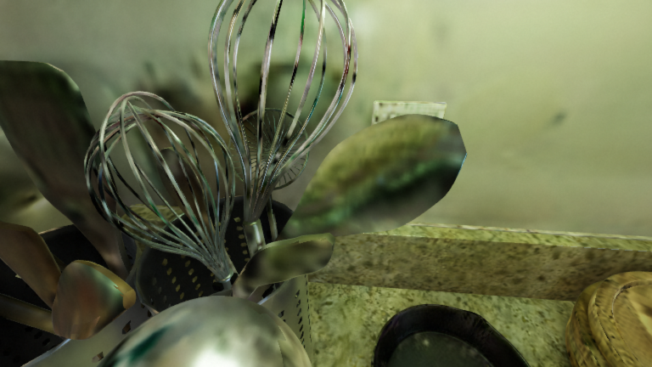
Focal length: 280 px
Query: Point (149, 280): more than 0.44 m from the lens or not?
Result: nope
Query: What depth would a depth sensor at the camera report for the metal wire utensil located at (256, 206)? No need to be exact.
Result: approximately 0.21 m
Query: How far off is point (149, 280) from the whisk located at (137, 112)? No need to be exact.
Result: approximately 0.13 m
